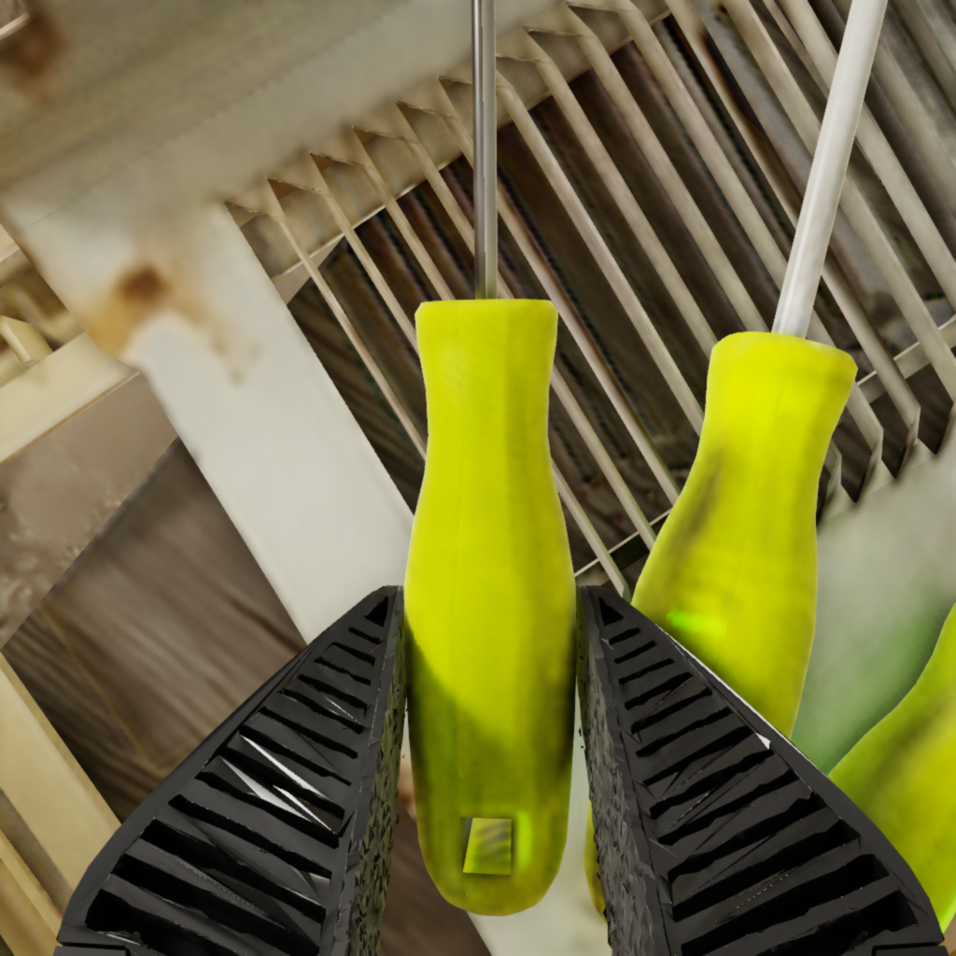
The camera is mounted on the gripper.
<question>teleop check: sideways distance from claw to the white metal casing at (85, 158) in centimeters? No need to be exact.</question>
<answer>left by 7cm</answer>
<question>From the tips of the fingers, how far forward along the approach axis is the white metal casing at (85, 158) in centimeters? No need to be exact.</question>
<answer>7cm</answer>
